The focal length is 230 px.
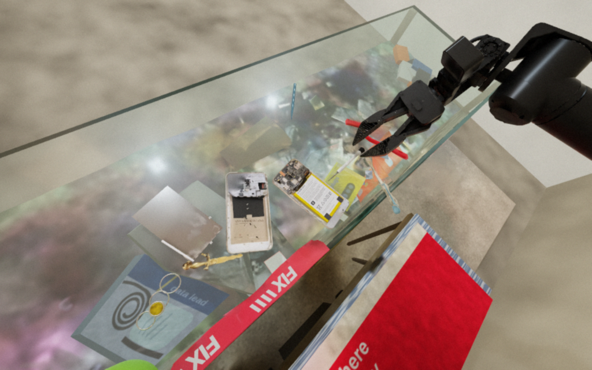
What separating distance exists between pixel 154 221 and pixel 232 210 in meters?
0.128

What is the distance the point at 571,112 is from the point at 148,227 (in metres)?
0.698

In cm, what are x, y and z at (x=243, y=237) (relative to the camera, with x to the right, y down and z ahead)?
(-9.4, 9.5, 40.8)

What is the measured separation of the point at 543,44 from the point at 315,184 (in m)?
0.435

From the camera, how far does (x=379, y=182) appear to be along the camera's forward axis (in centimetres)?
51.5

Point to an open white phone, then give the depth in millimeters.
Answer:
(295, 176), 475 millimeters

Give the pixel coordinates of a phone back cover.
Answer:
(236, 224)

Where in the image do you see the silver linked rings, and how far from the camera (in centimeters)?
(152, 309), 33.6 centimeters

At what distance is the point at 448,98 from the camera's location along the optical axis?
41.6 centimetres

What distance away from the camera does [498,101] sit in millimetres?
394

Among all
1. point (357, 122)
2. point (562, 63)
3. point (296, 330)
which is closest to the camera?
point (562, 63)

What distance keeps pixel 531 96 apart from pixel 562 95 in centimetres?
4.0

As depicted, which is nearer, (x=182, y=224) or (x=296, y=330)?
(x=182, y=224)

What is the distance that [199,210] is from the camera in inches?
16.11

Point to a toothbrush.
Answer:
(367, 160)

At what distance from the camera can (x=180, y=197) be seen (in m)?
0.411

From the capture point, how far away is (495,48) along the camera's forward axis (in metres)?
0.367

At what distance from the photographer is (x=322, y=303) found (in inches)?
50.20

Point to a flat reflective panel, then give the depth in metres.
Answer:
(195, 234), 0.392 metres

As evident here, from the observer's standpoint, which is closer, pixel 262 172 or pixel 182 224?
pixel 182 224

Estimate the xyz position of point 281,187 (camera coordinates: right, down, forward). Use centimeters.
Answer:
(-3.0, 0.4, 45.8)

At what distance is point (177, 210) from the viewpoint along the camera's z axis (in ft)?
1.315
